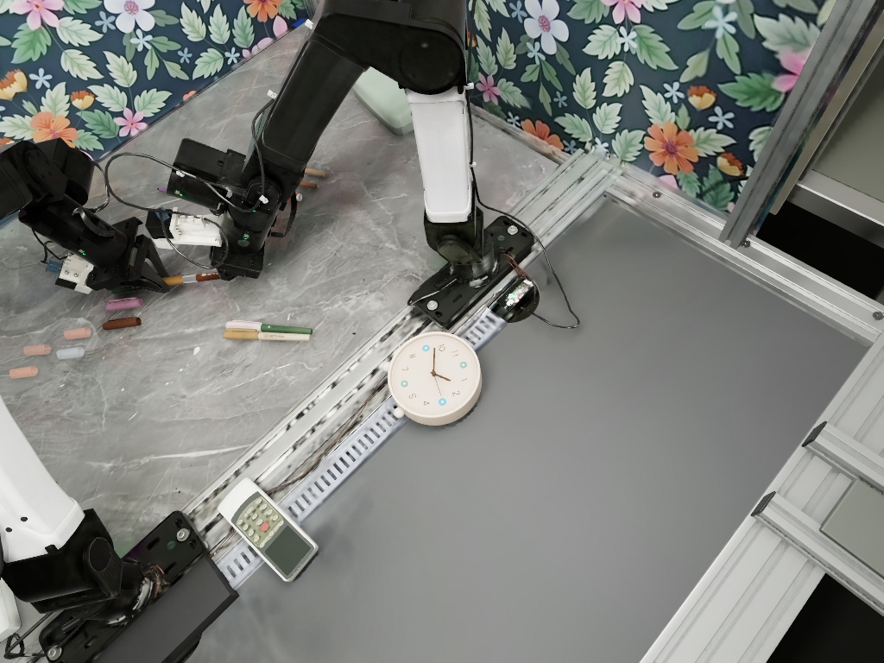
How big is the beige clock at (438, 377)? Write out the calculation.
Real span ≈ 12.2 cm
Edges: (389, 390), (479, 367)
Span in pixels = √((479 − 389)² + (390 − 367)²) = 93 px
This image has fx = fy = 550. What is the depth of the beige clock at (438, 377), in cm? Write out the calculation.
Distance = focal length × real span / span in pixels = 550 × 12.2 / 93 = 72.2 cm
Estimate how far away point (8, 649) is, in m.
0.59
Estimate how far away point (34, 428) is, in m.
0.81
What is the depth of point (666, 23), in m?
0.69
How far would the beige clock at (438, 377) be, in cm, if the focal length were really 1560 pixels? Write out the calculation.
Distance = focal length × real span / span in pixels = 1560 × 12.2 / 93 = 204.6 cm
